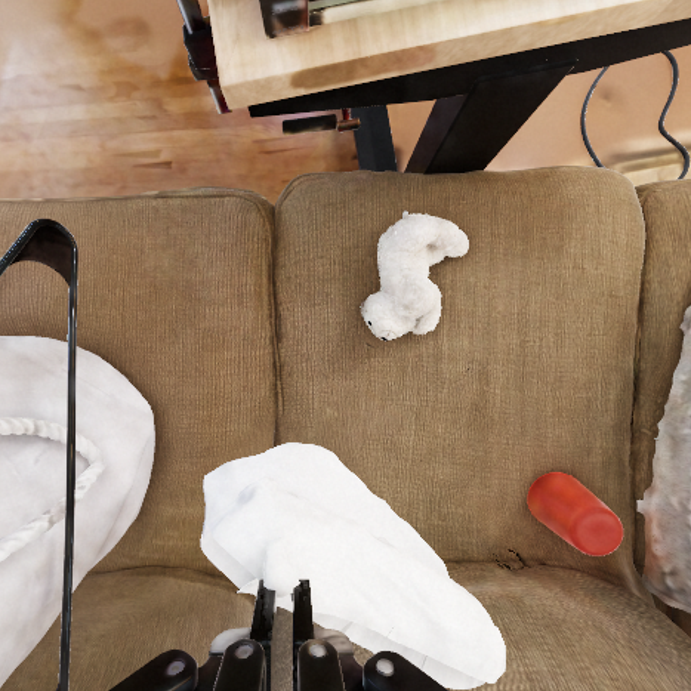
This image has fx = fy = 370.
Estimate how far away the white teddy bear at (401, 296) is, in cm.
47.0
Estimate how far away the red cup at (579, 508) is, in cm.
45.7
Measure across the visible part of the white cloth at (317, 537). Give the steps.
Actual span ≈ 18.7 cm
Opposite edges: (204, 486), (488, 614)
Apparent span = √((488 - 204)² + (614 - 486)²) = 312 px
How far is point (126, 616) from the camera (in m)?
0.47
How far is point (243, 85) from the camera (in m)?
0.32
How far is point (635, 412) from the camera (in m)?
0.54
